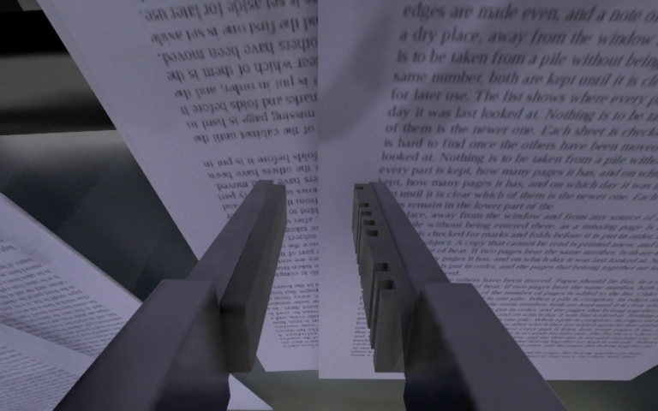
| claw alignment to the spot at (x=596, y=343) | Right: 15.3 cm and down: 11.2 cm. |
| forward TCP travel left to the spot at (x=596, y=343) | 6.4 cm. |
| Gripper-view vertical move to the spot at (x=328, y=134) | Up. |
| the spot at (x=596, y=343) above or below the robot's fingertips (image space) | Below. |
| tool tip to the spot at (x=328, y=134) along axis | 2.0 cm. |
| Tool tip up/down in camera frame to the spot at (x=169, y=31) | Up. |
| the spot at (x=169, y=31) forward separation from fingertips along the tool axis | 1.8 cm. |
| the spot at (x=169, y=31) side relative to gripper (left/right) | Left. |
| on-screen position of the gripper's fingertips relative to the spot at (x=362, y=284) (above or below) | Above. |
